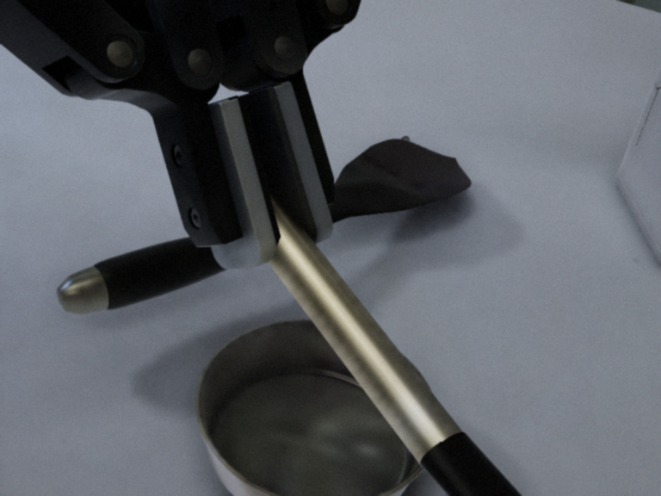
- Depth of the turner at pixel 430,450 from the viewer?
Options: 40.7cm | 21.0cm
- 21.0cm
- quick q: the black utensil at pixel 377,179 farther from cam than pixel 172,177?
Options: No | Yes
- Yes
- Work out how far the black utensil at pixel 377,179 is from the turner at pixel 430,450.
Options: 34.9cm | 69.8cm
- 34.9cm
- between pixel 135,324 and pixel 192,131 which is further from camera
Options: pixel 135,324 | pixel 192,131
- pixel 135,324
